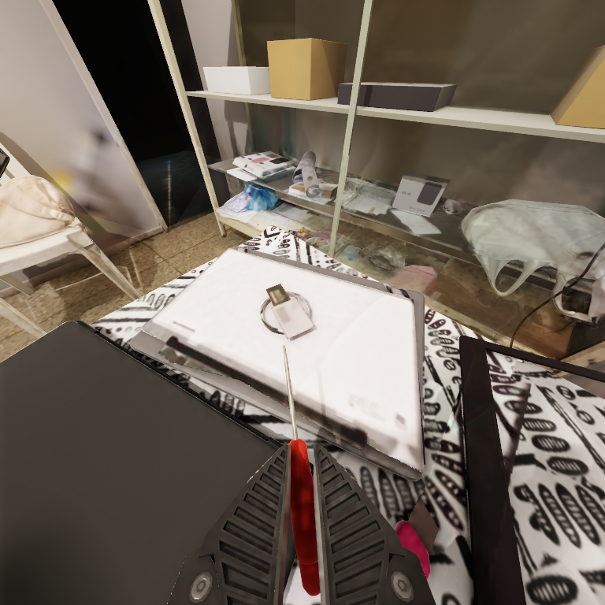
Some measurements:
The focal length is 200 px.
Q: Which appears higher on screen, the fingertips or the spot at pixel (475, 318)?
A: the spot at pixel (475, 318)
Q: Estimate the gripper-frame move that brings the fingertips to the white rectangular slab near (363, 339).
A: right 7.2 centimetres, up 2.9 centimetres, forward 13.6 centimetres
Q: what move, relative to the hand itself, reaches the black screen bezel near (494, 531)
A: right 13.7 centimetres, down 8.1 centimetres, forward 3.3 centimetres
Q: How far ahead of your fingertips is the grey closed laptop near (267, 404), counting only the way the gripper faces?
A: ~8.7 centimetres
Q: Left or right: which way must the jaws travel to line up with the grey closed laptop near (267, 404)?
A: left
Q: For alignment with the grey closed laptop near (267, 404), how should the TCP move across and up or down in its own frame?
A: left 3.3 centimetres, down 2.0 centimetres
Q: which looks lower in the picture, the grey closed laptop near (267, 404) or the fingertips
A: the fingertips
